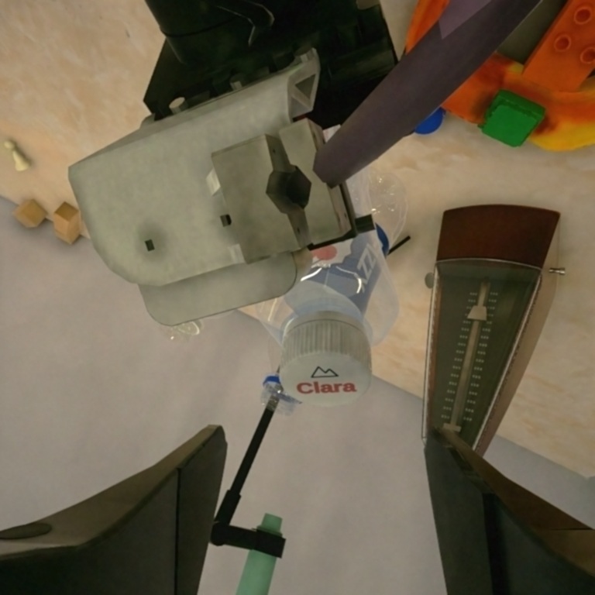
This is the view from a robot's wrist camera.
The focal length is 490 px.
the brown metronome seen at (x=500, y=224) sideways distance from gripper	13.7 cm to the right
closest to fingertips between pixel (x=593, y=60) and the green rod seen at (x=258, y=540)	pixel (x=593, y=60)
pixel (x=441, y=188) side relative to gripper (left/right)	right
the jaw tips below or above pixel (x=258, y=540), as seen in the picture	above
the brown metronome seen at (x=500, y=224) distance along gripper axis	26.0 cm
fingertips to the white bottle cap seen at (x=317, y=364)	1.9 cm
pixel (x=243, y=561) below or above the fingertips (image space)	below
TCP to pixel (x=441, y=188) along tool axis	29.6 cm
